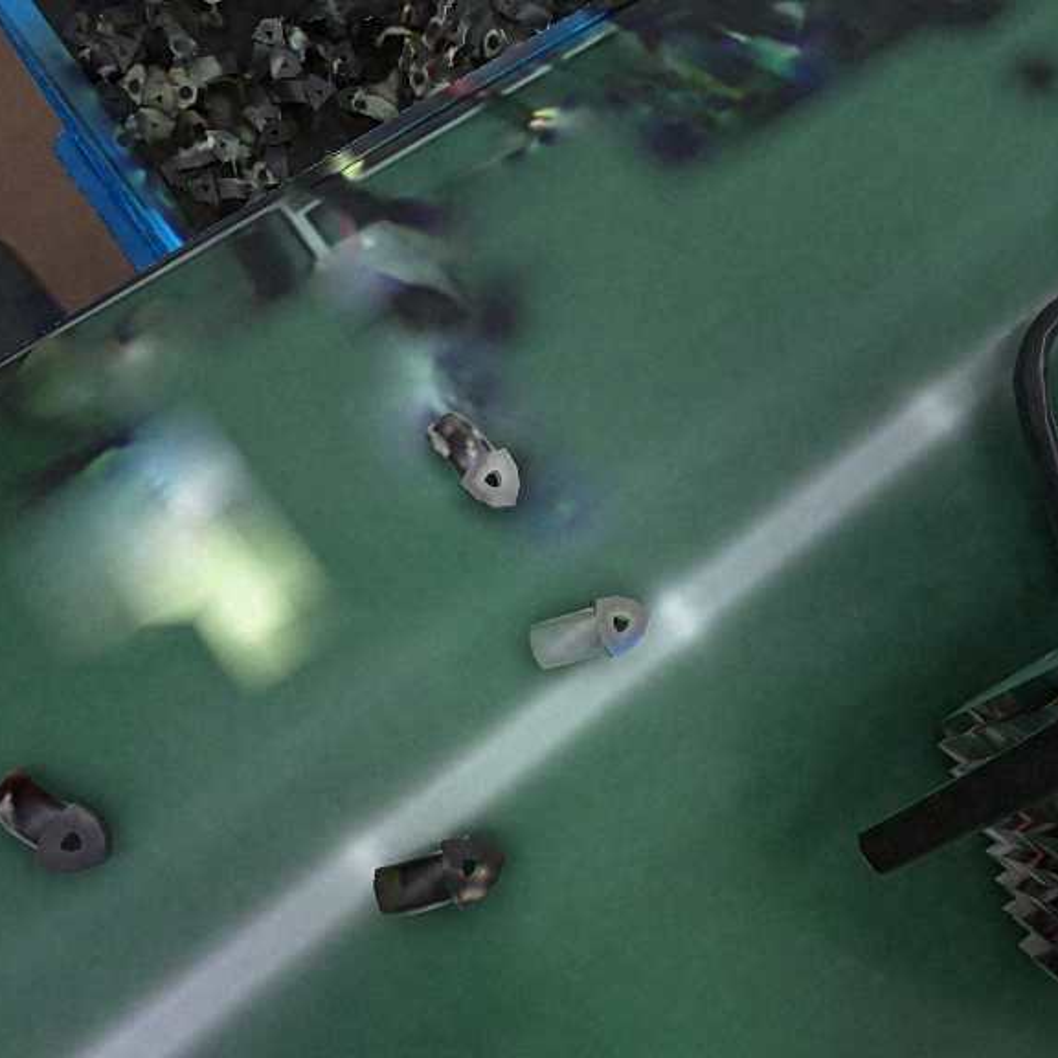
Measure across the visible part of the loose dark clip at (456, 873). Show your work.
Physical span ≈ 3.6 cm
Edges: (373, 887), (503, 866)
Span in the image = √((503 − 373)² + (887 − 866)²) = 132 px
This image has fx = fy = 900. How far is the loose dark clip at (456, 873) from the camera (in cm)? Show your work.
Depth = focal length × physical span ÷ span in the image = 900 × 3.6 ÷ 132 = 24.5 cm
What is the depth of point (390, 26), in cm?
52.4
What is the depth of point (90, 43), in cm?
51.6
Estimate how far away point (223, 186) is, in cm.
50.6
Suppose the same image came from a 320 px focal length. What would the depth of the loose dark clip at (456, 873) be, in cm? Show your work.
Depth = focal length × physical span ÷ span in the image = 320 × 3.6 ÷ 132 = 8.7 cm
